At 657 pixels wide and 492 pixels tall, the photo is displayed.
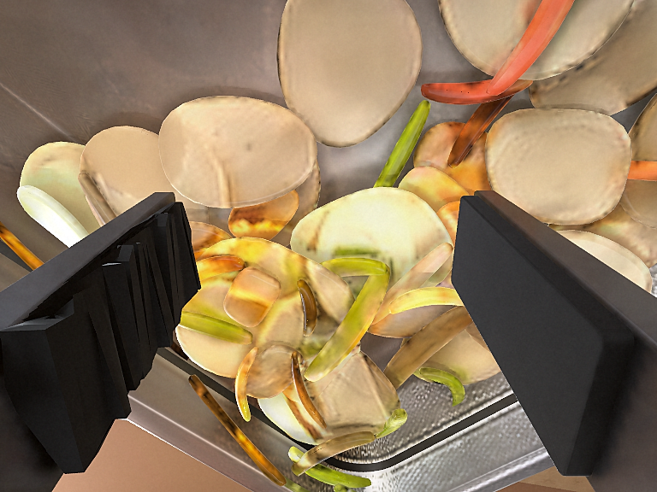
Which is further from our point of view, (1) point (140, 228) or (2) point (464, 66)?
(2) point (464, 66)

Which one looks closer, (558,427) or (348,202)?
(558,427)

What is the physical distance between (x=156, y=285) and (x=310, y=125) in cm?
8.5

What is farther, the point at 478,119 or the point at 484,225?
the point at 478,119

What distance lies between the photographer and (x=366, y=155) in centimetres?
14.4

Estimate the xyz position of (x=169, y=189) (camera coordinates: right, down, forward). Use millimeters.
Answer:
(-52, -19, 142)

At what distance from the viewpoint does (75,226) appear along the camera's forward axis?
0.459ft

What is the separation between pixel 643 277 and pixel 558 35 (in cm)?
8.0

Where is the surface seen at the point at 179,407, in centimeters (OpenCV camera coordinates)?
(-5.4, 5.8, 15.5)

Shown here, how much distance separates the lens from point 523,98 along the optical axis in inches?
5.21

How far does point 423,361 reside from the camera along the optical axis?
0.158 metres

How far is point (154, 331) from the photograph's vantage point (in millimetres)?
69

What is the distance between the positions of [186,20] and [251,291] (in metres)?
0.084

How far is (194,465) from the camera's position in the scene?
5.721ft

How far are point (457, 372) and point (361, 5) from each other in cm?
13.7

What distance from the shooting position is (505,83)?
4.72 inches

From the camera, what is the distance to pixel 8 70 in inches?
5.36
